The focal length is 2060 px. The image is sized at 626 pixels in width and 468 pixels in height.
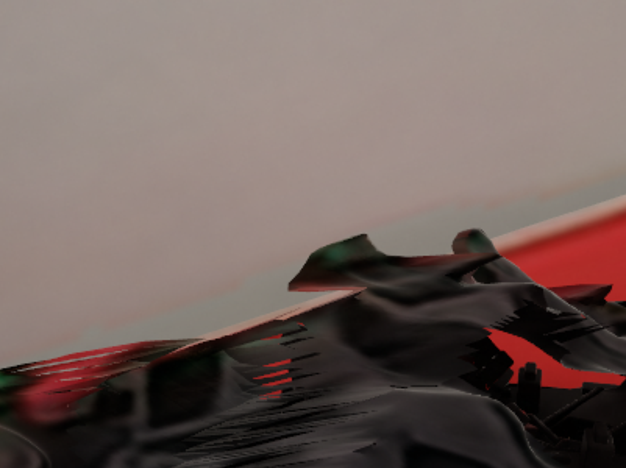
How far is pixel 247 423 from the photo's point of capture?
294 mm

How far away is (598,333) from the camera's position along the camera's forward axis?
1.038 ft

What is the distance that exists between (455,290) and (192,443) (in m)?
0.045

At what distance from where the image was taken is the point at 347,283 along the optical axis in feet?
0.981

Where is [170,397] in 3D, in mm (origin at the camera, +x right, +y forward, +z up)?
(-22, 313, -25)

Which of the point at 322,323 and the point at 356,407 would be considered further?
the point at 322,323

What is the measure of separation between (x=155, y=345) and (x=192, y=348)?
3.3 cm

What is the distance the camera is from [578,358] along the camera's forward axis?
0.306m

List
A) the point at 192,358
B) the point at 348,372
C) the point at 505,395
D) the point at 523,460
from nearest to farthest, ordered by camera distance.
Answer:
the point at 523,460 → the point at 348,372 → the point at 192,358 → the point at 505,395

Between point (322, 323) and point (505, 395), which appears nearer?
point (322, 323)

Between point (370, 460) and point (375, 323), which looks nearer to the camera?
point (370, 460)

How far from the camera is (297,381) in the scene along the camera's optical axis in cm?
29.9

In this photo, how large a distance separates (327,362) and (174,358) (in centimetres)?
3.3

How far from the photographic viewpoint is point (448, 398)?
0.854 feet

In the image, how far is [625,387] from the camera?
326 mm

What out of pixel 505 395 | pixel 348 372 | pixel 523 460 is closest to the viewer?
pixel 523 460

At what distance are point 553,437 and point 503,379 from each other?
40 mm

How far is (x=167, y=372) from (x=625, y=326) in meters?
0.075

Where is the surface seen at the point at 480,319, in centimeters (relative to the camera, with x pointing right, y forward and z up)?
(2.3, 27.9, -1.1)

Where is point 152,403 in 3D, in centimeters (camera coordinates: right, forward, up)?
(-2.4, 31.2, -2.6)

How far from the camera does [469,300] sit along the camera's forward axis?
0.286 meters

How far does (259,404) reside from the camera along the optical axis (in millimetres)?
299
